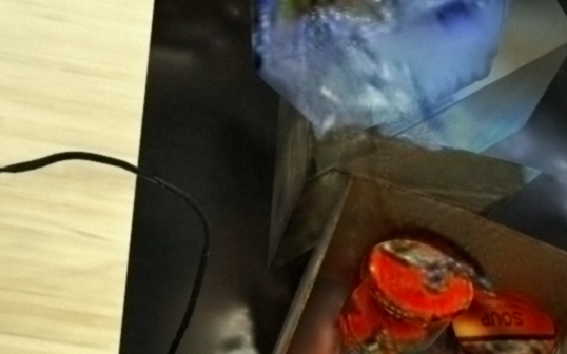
Depth of the spot at 204,178 from the viewer in m? No need to be exact.
1.8
closer to camera: the spot at 106,219 or the spot at 550,176?
spot at 106,219
What's the range from the camera to the spot at 302,131 in m? No need to be exact.
1.7
Report the point-to-point distance between the spot at 204,178 and the spot at 302,131. Give it in m. No need to be exact.
0.2
How far is the spot at 478,198 from where the picture was taken in m? No need to be exact.
1.6
The spot at 168,258 is how far from the camera in m? No need to be exact.
1.7
For this image, determine the depth of the spot at 221,228. Give it in m. No need to be exact.
1.8
